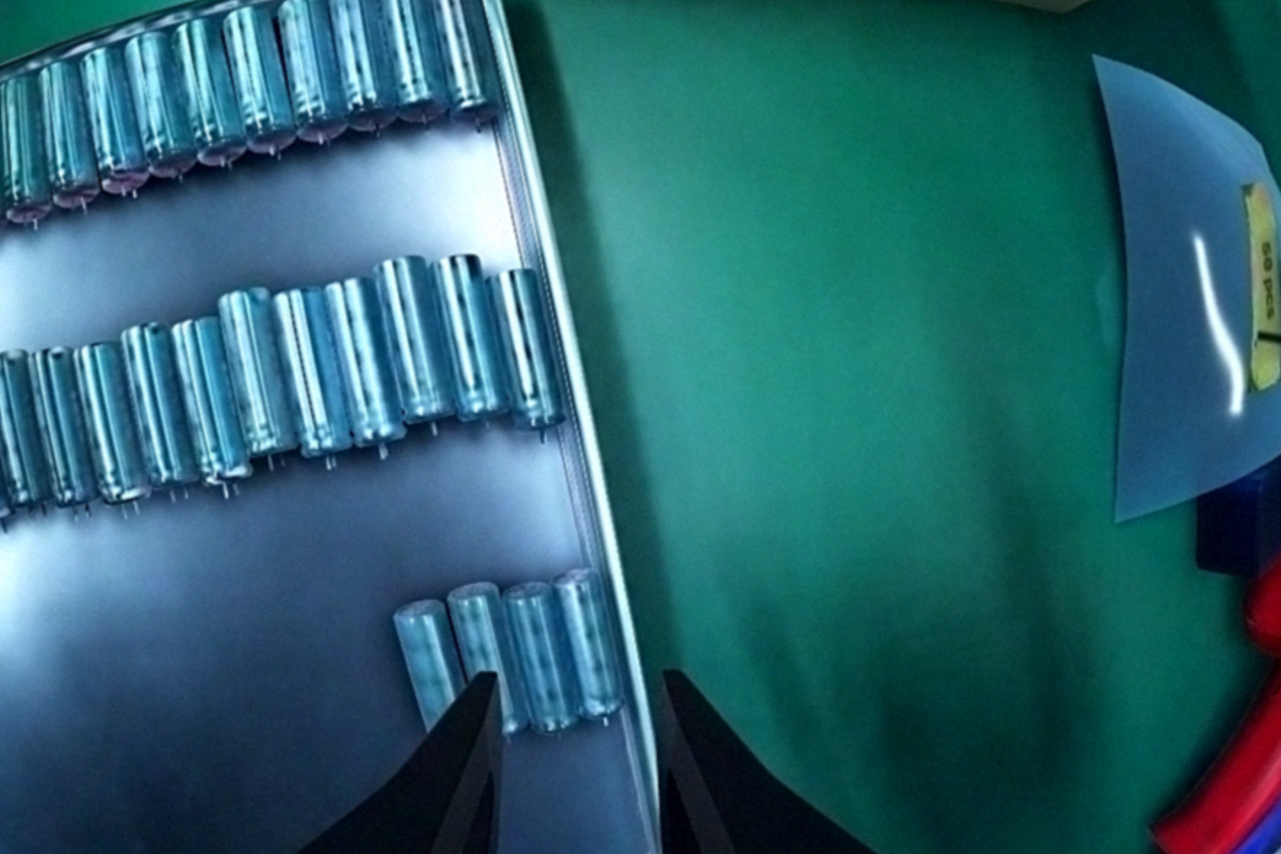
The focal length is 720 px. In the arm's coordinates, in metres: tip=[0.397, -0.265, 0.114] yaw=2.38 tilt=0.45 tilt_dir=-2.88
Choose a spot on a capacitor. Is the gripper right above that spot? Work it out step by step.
Capacitor: pixel (417, 620)
Going straight down, the gripper lands at: (494, 570)
Offset right in the picture: about -0.022 m
Offset up in the picture: about -0.009 m
Picture right, in the arm's axes = (cos(yaw), sin(yaw)) = (cos(2.38), sin(2.38)) = (-0.724, 0.690)
Picture up, in the arm's axes = (-sin(yaw), cos(yaw)) = (-0.690, -0.724)
Move = offset right * picture right + offset up * picture up = -0.022 * (-0.724, 0.690) + (-0.009) * (-0.690, -0.724) = (0.022, -0.009) m
Goal = tip + move = (0.397, -0.265) + (0.022, -0.009) = (0.419, -0.274) m
Distance to move = sqrt(0.022^2 + (-0.009)^2) = 0.024 m
Lined up (within 0.02 m)? 0.024 >= 0.02, so no
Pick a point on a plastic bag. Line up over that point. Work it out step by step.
Plastic bag: pixel (1229, 358)
Going straight down, the gripper lands at: (494, 570)
Offset right in the picture: about 0.330 m
Offset up in the picture: about 0.067 m
Picture right, in the arm's axes = (cos(yaw), sin(yaw)) = (cos(2.38), sin(2.38)) = (-0.724, 0.690)
Picture up, in the arm's axes = (-sin(yaw), cos(yaw)) = (-0.690, -0.724)
Move = offset right * picture right + offset up * picture up = 0.330 * (-0.724, 0.690) + 0.067 * (-0.690, -0.724) = (-0.285, 0.179) m
Goal = tip + move = (0.397, -0.265) + (-0.285, 0.179) = (0.112, -0.086) m
Distance to move = sqrt((-0.285)^2 + 0.179^2) = 0.337 m
Lined up already (within 0.02 m)? 0.337 >= 0.02, so no
